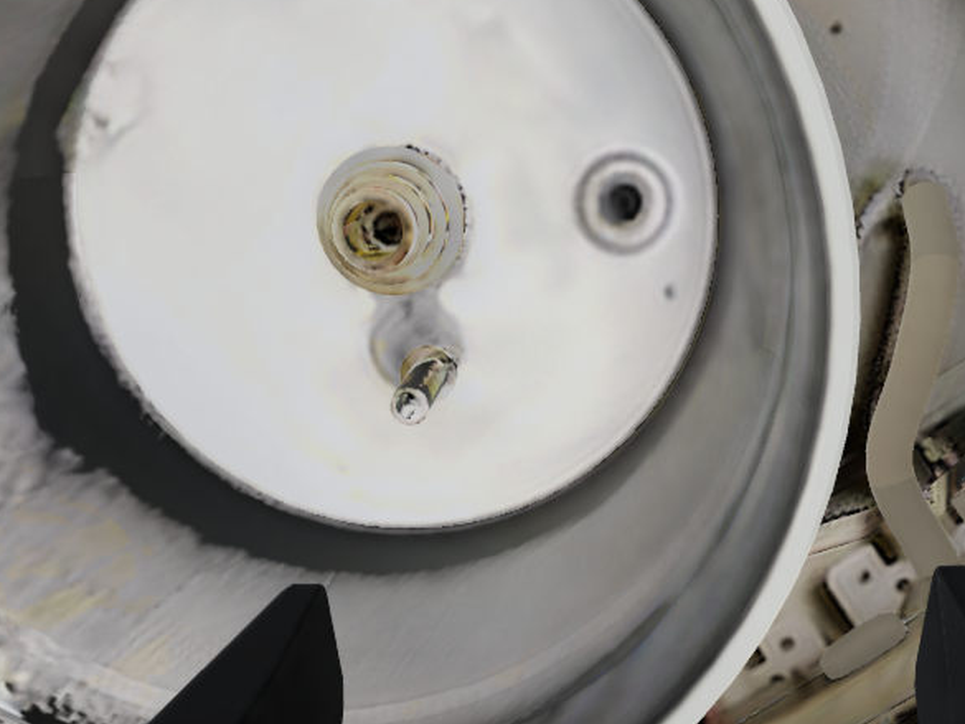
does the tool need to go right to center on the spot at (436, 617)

No.

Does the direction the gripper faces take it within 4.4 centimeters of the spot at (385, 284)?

No.

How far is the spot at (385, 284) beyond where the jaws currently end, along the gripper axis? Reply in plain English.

About 17.9 centimeters.

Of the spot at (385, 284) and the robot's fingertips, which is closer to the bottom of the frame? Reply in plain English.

The robot's fingertips are closer to the bottom edge than the spot at (385, 284).

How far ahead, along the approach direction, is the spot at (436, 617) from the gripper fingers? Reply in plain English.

10.8 centimeters or so.

